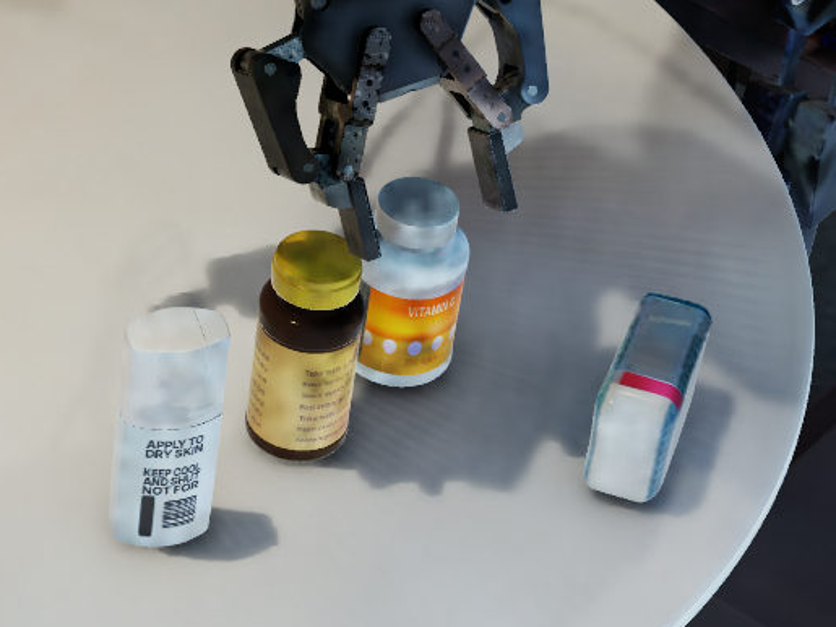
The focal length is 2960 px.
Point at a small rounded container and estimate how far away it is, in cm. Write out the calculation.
Position in the image: (661, 395)
Opposite edges: (612, 495), (677, 297)
Size in pixels = √((677 - 612)² + (495 - 297)²) = 208 px
True size ≈ 10.5 cm
Depth = focal length × true size / size in pixels = 2960 × 10.5 / 208 = 149.4 cm
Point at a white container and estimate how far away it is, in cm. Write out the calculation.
Position in the image: (143, 478)
Opposite edges: (112, 473), (214, 482)
Size in pixels = √((214 - 112)² + (482 - 473)²) = 102 px
True size ≈ 4.6 cm
Depth = focal length × true size / size in pixels = 2960 × 4.6 / 102 = 133.5 cm
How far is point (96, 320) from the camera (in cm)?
145.8
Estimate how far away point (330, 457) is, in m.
1.40
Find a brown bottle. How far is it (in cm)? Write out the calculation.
Position in the image: (293, 371)
Opposite edges: (251, 365), (353, 380)
Size in pixels = √((353 - 251)² + (380 - 365)²) = 103 px
True size ≈ 4.8 cm
Depth = focal length × true size / size in pixels = 2960 × 4.8 / 103 = 137.9 cm
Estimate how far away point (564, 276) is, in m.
1.52
